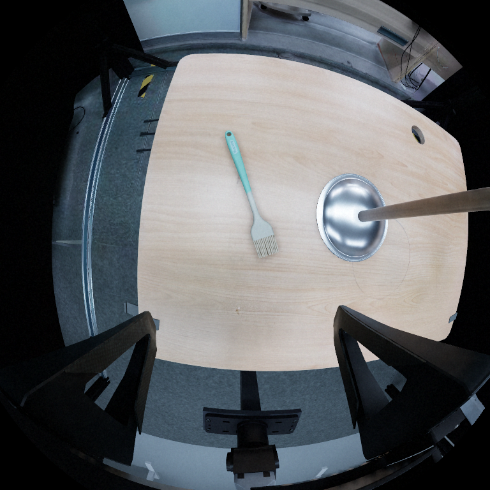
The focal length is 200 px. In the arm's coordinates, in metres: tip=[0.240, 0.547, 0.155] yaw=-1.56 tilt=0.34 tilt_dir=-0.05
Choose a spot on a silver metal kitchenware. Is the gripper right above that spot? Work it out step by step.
Silver metal kitchenware: pixel (345, 233)
Where the gripper would land: (239, 264)
Error right in the picture ≈ 0.161 m
Error up in the picture ≈ 0.041 m
Picture right, in the arm's axes = (cos(yaw), sin(yaw)) = (cos(-1.56), sin(-1.56)) = (0.011, -1.000)
Picture up, in the arm's axes = (-sin(yaw), cos(yaw)) = (1.000, 0.011)
Move = error right · picture right + error up · picture up = 0.161 · (0.011, -1.000) + 0.041 · (1.000, 0.011) = (0.043, -0.161) m
Target = tip + move = (0.240, 0.547) + (0.043, -0.161) = (0.283, 0.386) m
Distance to move = √(0.043² + (-0.161)²) = 0.167 m
Lined up (within 0.02 m)? 0.167 ≥ 0.02, so no
